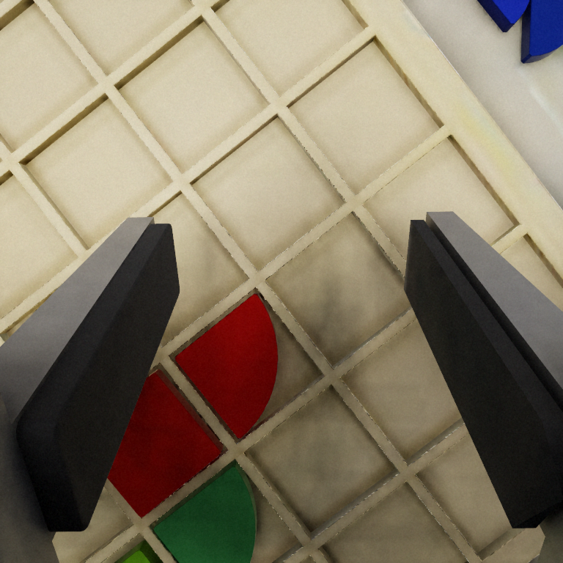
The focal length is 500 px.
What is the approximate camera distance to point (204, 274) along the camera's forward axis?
0.122 metres

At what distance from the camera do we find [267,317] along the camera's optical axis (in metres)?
0.117

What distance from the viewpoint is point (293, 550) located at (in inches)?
4.79

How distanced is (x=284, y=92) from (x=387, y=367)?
0.233 feet

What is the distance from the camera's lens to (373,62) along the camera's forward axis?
0.394 ft

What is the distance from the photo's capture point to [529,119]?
0.405ft

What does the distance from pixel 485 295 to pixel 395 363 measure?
0.069 metres

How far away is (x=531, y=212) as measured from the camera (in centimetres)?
11.7

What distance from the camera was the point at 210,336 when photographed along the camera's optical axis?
118 mm

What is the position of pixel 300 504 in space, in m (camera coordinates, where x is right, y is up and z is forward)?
(0.005, -0.055, 0.123)

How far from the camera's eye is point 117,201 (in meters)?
0.122

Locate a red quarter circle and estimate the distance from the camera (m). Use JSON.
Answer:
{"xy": [226, 352], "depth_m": 0.118}

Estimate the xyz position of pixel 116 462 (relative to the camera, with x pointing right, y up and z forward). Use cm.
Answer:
(-3.9, -4.3, 11.9)

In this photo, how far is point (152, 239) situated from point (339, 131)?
2.60 inches

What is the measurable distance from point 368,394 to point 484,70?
3.32 inches
